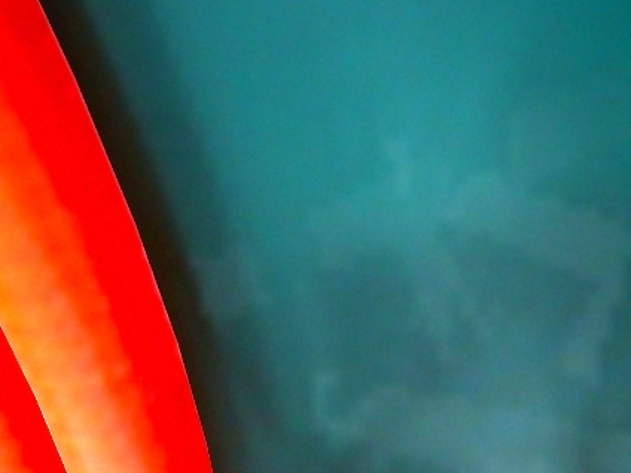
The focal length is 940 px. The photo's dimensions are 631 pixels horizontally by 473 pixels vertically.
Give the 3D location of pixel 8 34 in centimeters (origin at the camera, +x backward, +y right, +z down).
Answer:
(-9.5, -3.0, -2.0)

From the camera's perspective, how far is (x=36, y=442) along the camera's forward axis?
13.2 cm

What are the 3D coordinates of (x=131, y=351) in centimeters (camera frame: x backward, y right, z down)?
(-11.7, -2.2, 1.4)

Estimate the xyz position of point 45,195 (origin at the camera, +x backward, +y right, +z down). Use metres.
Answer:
(-0.102, -0.028, -0.004)

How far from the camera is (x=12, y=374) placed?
126 millimetres

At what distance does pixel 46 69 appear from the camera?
9.9 centimetres

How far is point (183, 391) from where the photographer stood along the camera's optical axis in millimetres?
128

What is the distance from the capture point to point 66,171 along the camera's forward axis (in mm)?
103

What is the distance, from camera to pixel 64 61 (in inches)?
4.09

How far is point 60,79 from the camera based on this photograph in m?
0.101

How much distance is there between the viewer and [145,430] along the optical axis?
4.85 inches

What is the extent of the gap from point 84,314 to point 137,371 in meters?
0.012

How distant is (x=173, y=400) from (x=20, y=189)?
0.125 feet

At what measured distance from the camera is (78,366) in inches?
4.51
